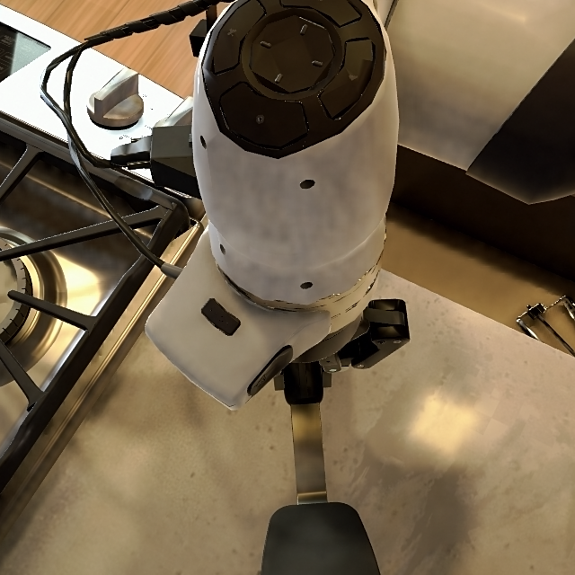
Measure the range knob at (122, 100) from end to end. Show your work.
True size ≈ 5.5 cm
Edge pixels: (94, 124), (139, 87)
Apparent size = √((139 − 94)² + (124 − 87)²) = 58 px
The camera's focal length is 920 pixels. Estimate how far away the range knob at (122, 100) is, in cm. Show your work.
Distance = focal length × true size / apparent size = 920 × 5.5 / 58 = 87.2 cm
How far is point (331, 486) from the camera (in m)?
0.683
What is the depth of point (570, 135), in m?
0.374
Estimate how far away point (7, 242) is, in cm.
81.4
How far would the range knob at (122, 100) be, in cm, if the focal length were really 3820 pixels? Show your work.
Distance = focal length × true size / apparent size = 3820 × 5.5 / 58 = 362.2 cm
